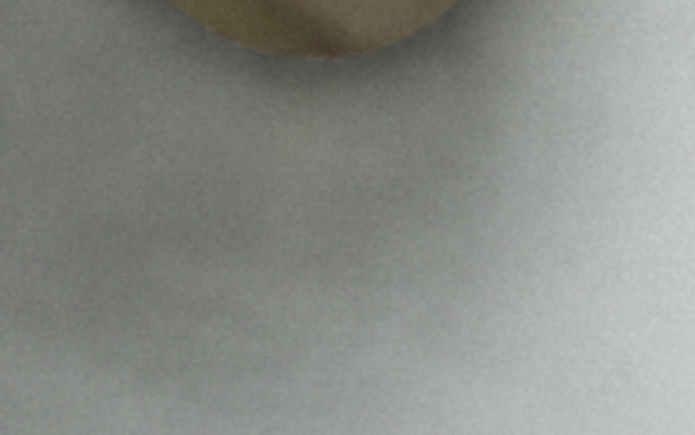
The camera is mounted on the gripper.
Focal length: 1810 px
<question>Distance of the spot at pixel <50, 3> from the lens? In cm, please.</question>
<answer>The distance between the lens and the spot at pixel <50, 3> is 15.9 centimetres.</answer>
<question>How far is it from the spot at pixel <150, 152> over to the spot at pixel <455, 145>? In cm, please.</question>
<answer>From the spot at pixel <150, 152> to the spot at pixel <455, 145> it is 2.8 centimetres.</answer>
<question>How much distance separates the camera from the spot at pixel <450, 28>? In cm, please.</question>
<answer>The spot at pixel <450, 28> lies at roughly 16.0 centimetres from the camera.</answer>
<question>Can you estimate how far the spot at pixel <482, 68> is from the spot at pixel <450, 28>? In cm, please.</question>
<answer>Taking depth into account, the spot at pixel <450, 28> and the spot at pixel <482, 68> are 0.5 centimetres apart.</answer>
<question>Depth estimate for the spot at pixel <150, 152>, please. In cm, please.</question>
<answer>The distance between the lens and the spot at pixel <150, 152> is 16.2 centimetres.</answer>
